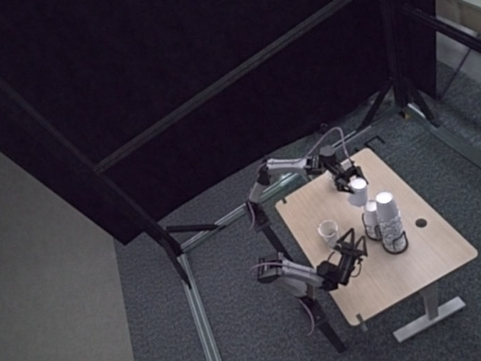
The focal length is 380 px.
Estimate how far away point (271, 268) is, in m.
1.47
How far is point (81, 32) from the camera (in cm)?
227.4
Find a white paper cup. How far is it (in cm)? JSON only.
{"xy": [359, 199], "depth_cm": 158.8}
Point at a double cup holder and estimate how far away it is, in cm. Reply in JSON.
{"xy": [407, 243], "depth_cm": 172.3}
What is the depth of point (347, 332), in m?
2.33
